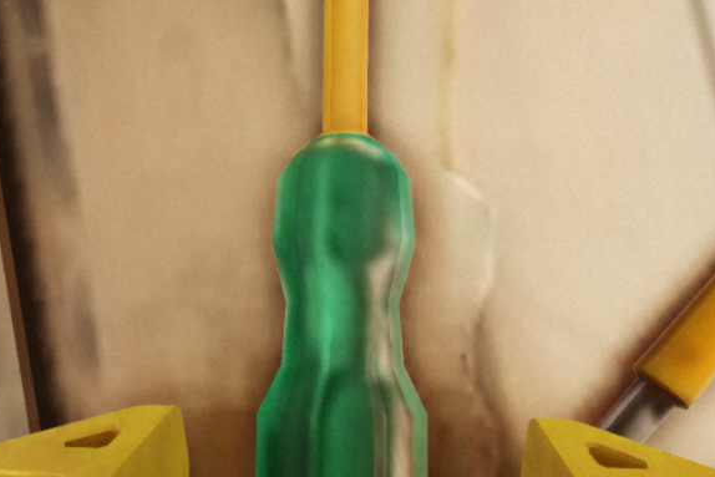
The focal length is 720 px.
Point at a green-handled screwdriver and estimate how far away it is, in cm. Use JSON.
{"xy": [326, 457], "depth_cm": 9.6}
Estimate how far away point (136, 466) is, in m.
0.08
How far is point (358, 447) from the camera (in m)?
0.10
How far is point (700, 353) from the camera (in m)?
0.11
